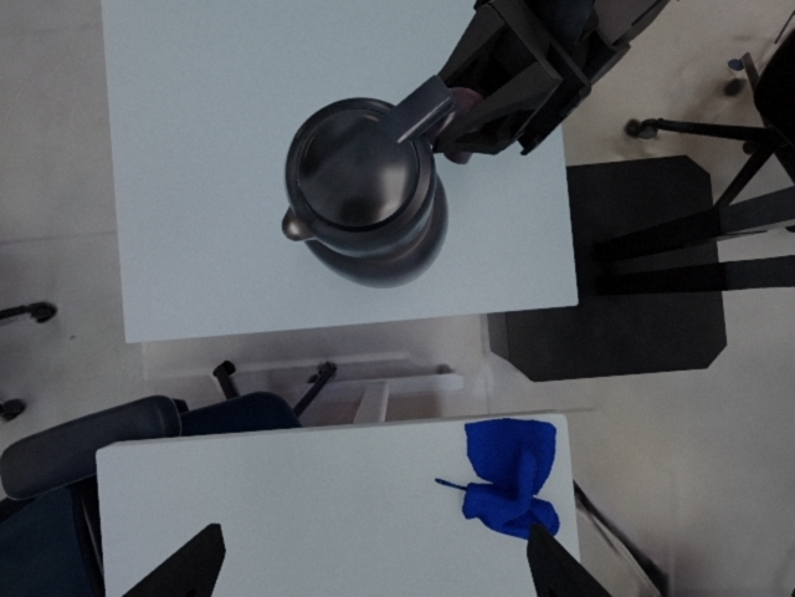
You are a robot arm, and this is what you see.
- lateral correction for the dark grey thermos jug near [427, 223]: right
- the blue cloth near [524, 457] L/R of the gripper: right
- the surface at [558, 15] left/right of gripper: right
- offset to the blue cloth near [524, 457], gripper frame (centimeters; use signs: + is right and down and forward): (15.0, 16.5, 20.9)
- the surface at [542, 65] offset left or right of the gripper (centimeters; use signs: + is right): 9.9
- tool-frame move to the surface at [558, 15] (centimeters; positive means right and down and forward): (10.9, -22.0, 16.5)
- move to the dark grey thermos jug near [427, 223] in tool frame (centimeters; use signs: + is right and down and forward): (3.0, -9.2, 16.3)
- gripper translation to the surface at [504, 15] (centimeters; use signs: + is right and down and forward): (7.6, -22.1, 16.7)
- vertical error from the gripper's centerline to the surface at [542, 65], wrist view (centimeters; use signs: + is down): -18.9
